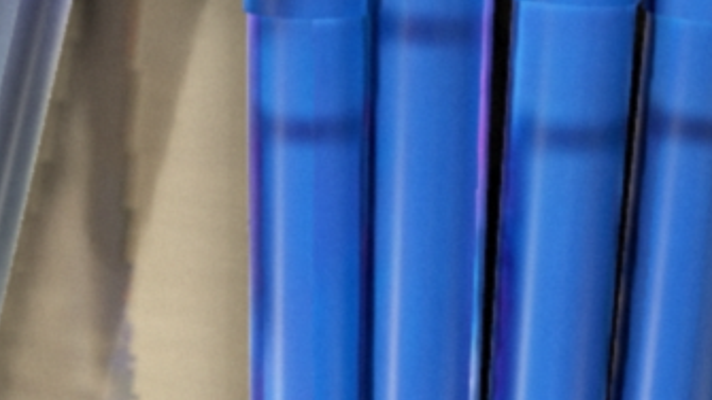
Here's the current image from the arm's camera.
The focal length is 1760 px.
Tell me how far into the scene point column 296, row 371 sits, measured from the camera. Give it in cm. Just the number. 17.0
Guess how far point column 428, row 309 is from the lens. Give it in cm. Just the number. 16.8
What's the camera's distance to point column 266, row 179? Give it in cm. Just the number. 16.6
distance from camera to point column 407, row 343? Give it in cm. Just the number. 16.9
does point column 358, row 156 sit further than 9 cm away from the lens
(Y/N) Y
What's the distance to point column 103, row 267 from the camera position? Give it in cm. Just the number. 18.0
Tell me the distance from the viewpoint to point column 636, row 79. Give it in cm. Just the number. 17.4
